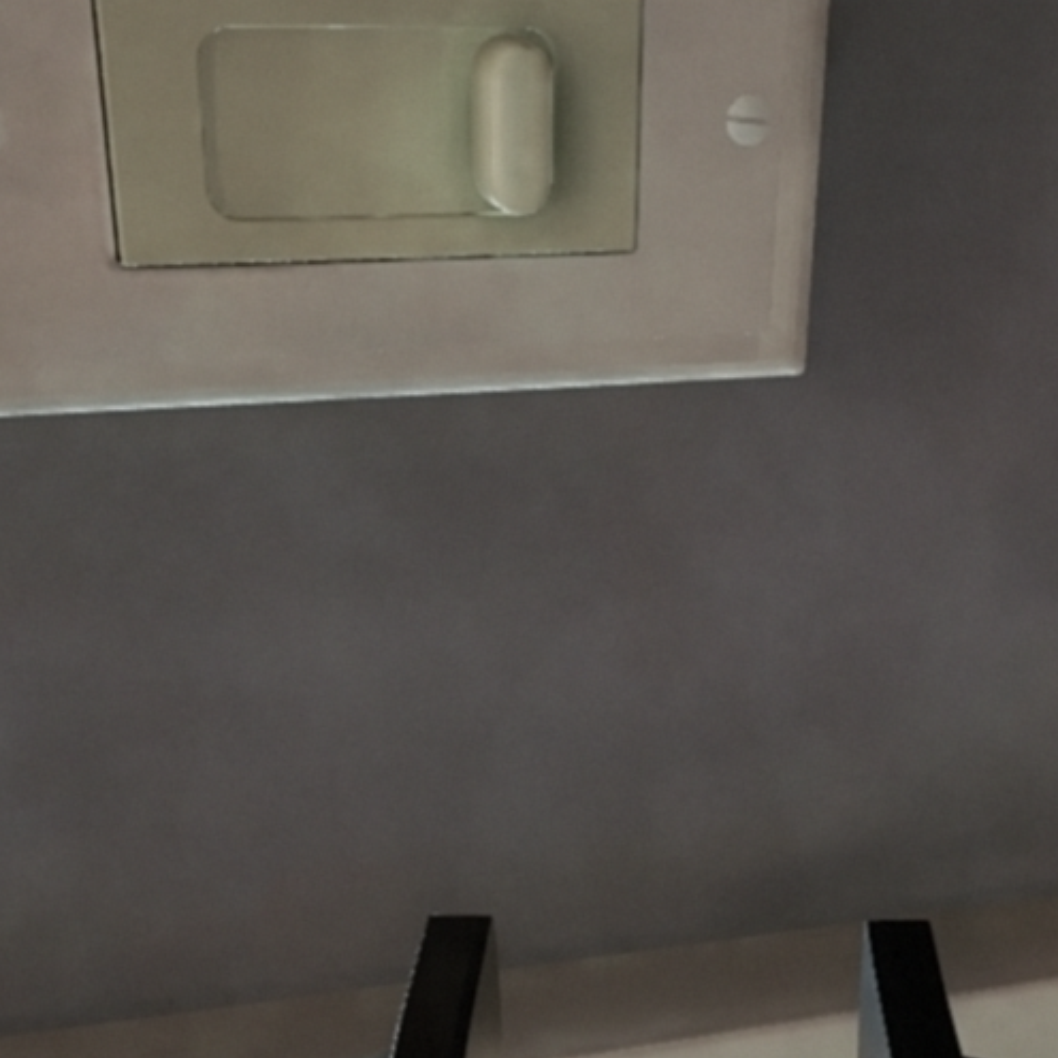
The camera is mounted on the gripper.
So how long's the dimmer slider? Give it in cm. 2.1 centimetres
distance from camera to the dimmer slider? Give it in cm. 24.3 centimetres
